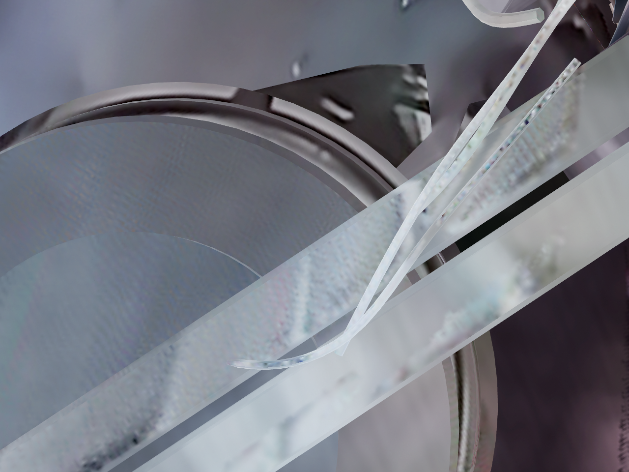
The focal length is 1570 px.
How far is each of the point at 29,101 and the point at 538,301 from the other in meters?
0.392

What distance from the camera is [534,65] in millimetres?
1117

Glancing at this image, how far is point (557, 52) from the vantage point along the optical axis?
3.665 feet

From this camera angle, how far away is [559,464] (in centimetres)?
111.2

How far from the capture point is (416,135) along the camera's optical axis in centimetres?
97.2

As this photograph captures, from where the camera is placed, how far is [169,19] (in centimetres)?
112.6

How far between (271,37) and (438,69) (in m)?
0.122

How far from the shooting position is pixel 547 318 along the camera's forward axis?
1114mm

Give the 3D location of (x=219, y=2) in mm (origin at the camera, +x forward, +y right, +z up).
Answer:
(1125, -68, 168)

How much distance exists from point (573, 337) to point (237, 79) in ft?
0.990

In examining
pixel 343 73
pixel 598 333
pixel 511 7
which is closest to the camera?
pixel 511 7

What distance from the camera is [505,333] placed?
1.115 meters

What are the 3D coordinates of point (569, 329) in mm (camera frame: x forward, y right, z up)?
(1113, 181, -66)

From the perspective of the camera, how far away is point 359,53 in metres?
1.122

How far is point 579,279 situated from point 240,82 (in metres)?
0.279

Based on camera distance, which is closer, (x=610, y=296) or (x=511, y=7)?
(x=511, y=7)

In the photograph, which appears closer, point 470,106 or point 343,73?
point 343,73

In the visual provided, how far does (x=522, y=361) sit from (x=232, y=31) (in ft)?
1.030

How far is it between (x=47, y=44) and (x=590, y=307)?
1.417 feet

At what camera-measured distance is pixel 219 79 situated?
1124 millimetres

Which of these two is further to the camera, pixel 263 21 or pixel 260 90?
pixel 263 21

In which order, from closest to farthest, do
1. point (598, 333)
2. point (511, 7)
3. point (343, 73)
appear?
point (511, 7), point (343, 73), point (598, 333)

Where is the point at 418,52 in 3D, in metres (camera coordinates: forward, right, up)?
(1.120, 0.074, 0.131)
